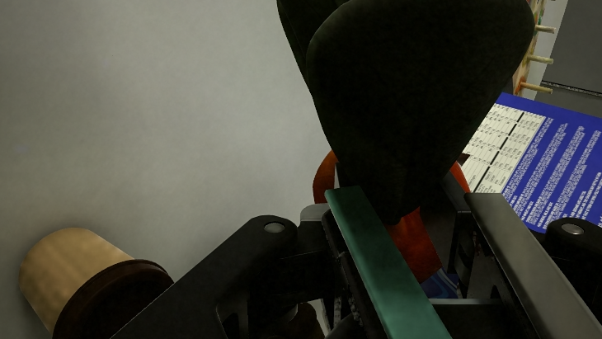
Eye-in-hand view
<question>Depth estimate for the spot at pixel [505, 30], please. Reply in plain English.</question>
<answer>The spot at pixel [505, 30] has a depth from the camera of 11.2 cm.</answer>
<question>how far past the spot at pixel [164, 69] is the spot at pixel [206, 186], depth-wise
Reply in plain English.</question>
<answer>The depth of the spot at pixel [206, 186] exceeds that of the spot at pixel [164, 69] by 4.8 cm.</answer>
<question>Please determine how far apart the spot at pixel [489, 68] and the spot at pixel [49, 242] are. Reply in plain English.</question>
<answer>The Euclidean distance from the spot at pixel [489, 68] to the spot at pixel [49, 242] measures 18.9 cm.</answer>
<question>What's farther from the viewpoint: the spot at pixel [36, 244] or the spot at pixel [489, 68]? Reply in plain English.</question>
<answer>Ranking the spot at pixel [36, 244] and the spot at pixel [489, 68] by depth, the farther comes out as the spot at pixel [36, 244].</answer>
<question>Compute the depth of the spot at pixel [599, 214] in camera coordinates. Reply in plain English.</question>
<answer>The spot at pixel [599, 214] appears at a camera distance of 37.4 cm.</answer>
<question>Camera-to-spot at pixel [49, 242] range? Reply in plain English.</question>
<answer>Seen from the camera, the spot at pixel [49, 242] lies at a depth of 20.5 cm.</answer>
